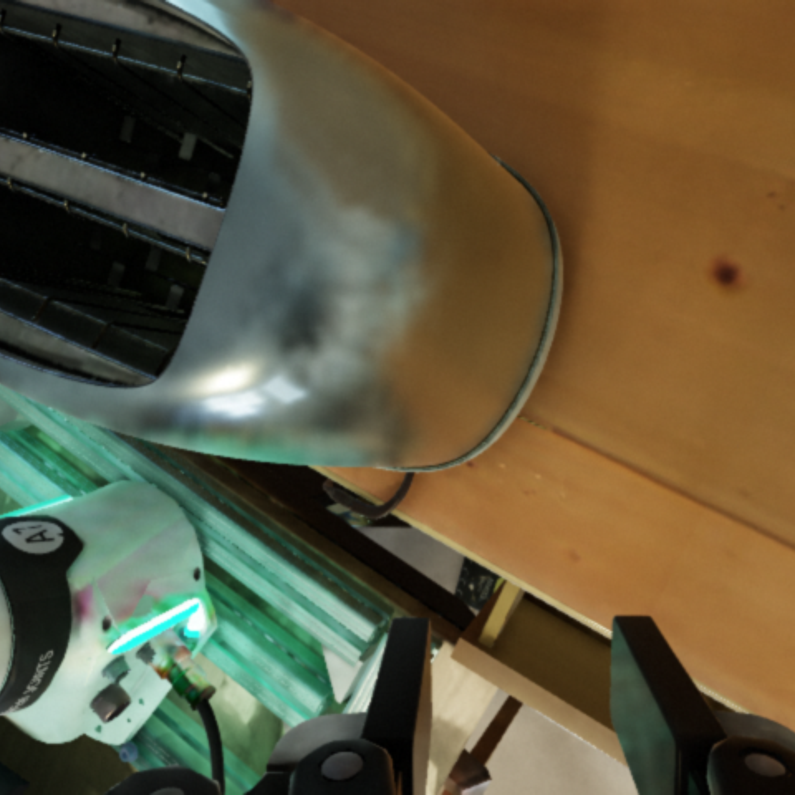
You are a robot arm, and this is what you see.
How far from the tips of my gripper is the toaster power cord at pixel (391, 505) in cm? Just the number.
21.2
10 centimetres forward along the gripper axis — would that still leave it short of the surface at (699, 55)?
yep
How do I reposition the tool tip sideways and up or down so it's aimed at the surface at (699, 55) in cm? Just the number. Count left and up as positive.
(-10.5, 20.3)
